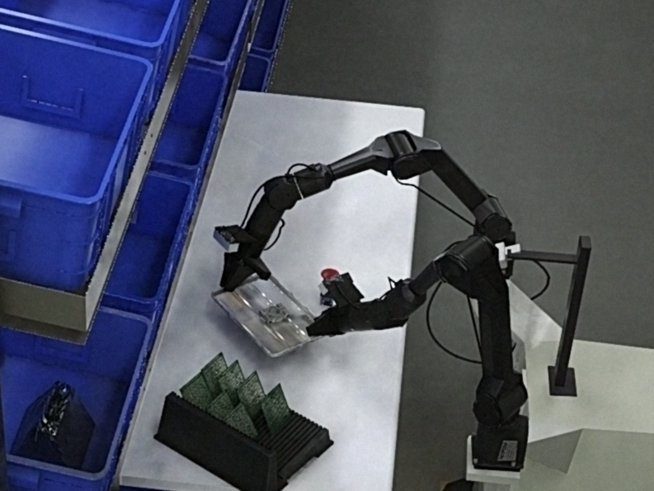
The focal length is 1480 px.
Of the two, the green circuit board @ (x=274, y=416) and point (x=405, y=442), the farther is point (x=405, y=442).
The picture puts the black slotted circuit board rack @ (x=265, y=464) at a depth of 2.61 meters.
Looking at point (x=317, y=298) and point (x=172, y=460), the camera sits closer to point (x=172, y=460).
